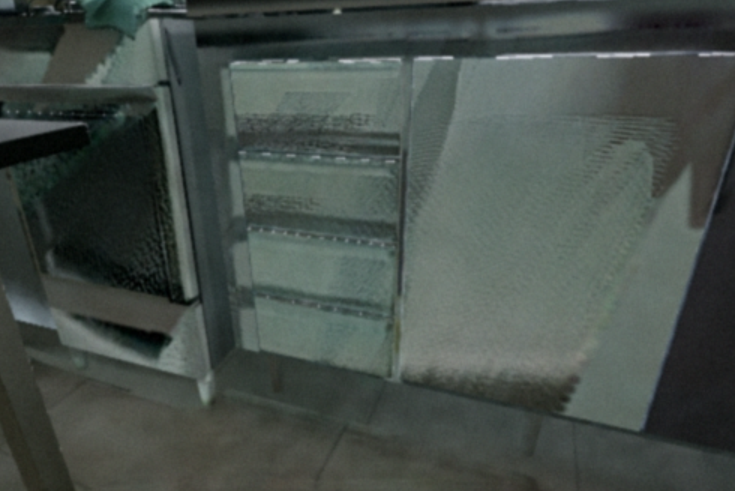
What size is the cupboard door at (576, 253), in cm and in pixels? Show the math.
Real size ≈ 60.5 cm
Edge pixels: (570, 415), (585, 55)
Size in pixels = √((585 - 570)² + (415 - 55)²) = 360 px
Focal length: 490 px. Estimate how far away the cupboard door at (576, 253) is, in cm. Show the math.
Distance from the camera = focal length · real size / size in pixels = 490 · 60.5 / 360 = 82.3 cm
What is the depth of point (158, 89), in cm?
89.5
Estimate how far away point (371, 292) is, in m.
0.951
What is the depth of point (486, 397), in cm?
95.0
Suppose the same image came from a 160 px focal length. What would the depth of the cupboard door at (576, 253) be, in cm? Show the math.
Distance from the camera = focal length · real size / size in pixels = 160 · 60.5 / 360 = 26.9 cm
